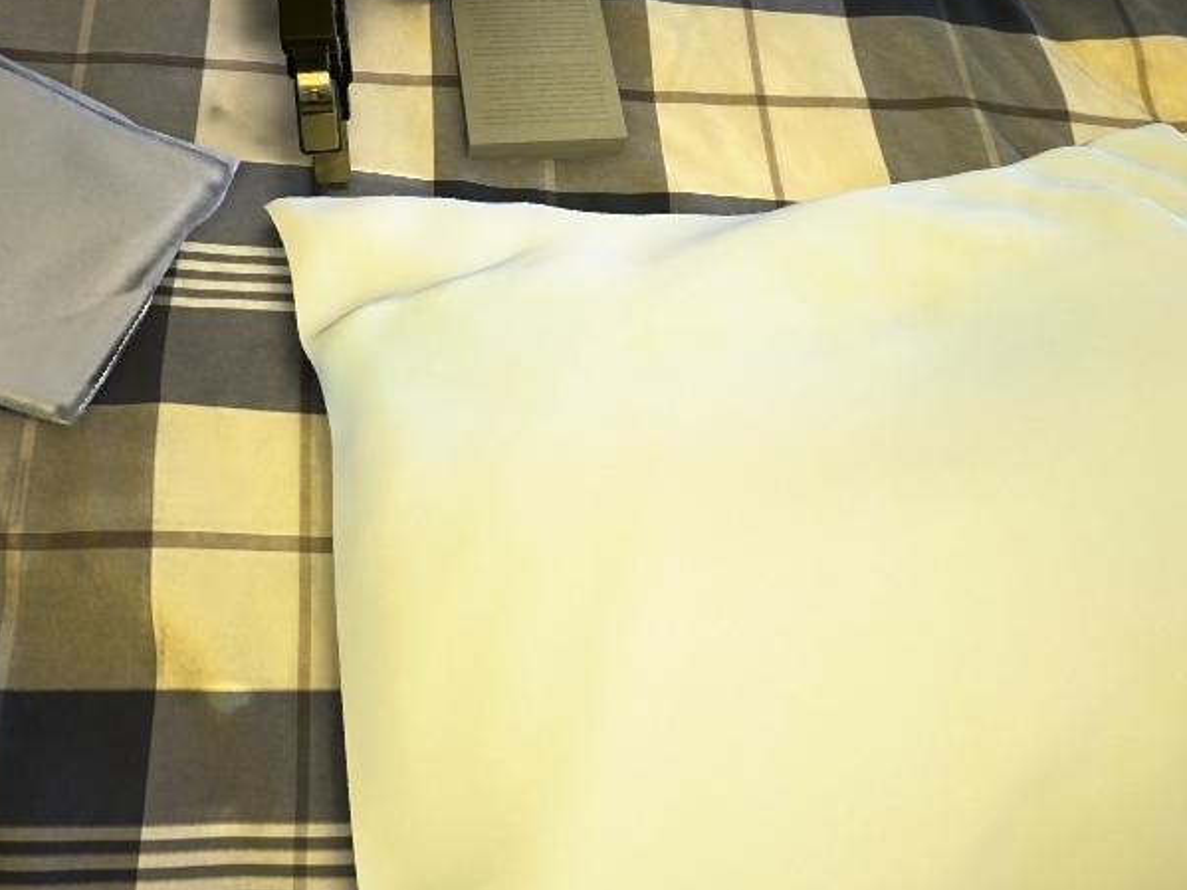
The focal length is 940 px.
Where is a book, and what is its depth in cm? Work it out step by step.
Position in the image: (536, 64)
Opposite edges: (455, 62), (608, 43)
Size in the image = sqrt((608 - 455)**2 + (62 - 43)**2) = 154 px
Physical size ~ 10.6 cm
Distance from the camera = focal length * physical size / size in the image = 940 * 10.6 / 154 = 64.7 cm
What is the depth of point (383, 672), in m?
0.422
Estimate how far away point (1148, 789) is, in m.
0.432
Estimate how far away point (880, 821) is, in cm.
40.6
